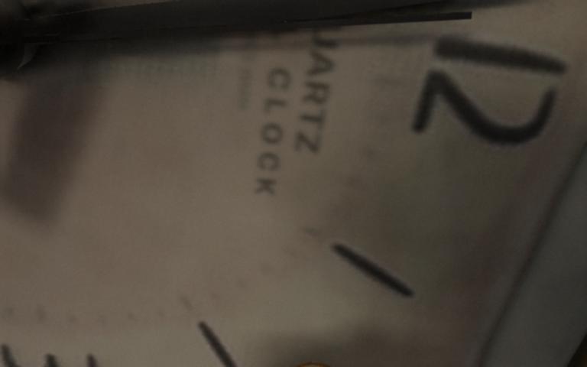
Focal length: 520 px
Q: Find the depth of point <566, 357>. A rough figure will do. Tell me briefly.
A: The distance from the camera to point <566, 357> is 10 cm.
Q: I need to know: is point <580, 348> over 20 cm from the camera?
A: No.
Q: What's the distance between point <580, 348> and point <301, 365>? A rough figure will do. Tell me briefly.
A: The estimated distance from point <301, 365> to point <580, 348> is 5 cm.
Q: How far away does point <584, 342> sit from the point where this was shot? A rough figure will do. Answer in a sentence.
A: The distance between the camera and point <584, 342> comes out to 10 cm.
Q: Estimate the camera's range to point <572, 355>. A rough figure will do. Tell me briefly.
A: In camera coordinates, point <572, 355> has a depth of 10 cm.
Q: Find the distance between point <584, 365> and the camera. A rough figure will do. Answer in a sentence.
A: The distance between the camera and point <584, 365> comes out to 10 cm.
